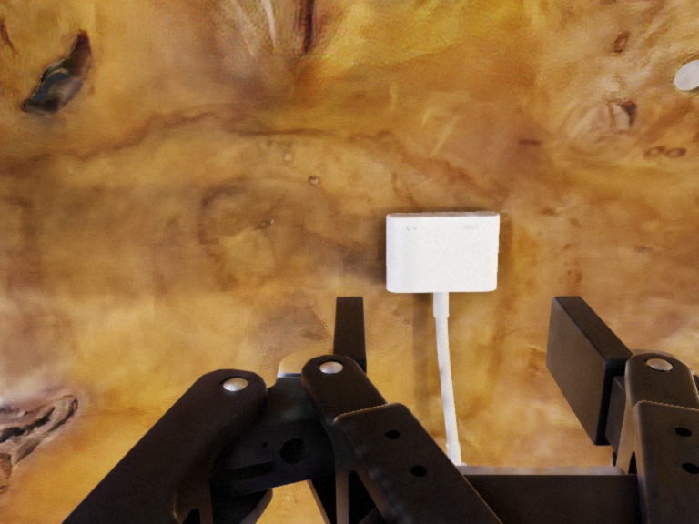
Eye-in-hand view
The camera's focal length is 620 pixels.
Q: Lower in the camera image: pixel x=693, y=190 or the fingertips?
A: In the camera image, the fingertips appear lower than pixel x=693, y=190.
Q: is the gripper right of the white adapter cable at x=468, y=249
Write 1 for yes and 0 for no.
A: 0
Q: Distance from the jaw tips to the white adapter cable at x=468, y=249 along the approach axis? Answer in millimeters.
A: Around 41 mm forward.
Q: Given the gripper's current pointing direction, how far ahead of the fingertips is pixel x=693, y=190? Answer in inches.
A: Roughly 1.3 in ahead of the tips.
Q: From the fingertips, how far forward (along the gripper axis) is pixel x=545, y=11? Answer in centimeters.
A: Pixel x=545, y=11 is 2.8 cm ahead.
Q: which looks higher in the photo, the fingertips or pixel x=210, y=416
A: In the photo, the fingertips appear higher than pixel x=210, y=416.
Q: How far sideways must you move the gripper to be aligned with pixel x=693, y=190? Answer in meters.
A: I'd say 0.078 m to the right.
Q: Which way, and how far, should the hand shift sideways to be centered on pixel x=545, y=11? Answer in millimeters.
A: Best guess: 25 mm to the right.
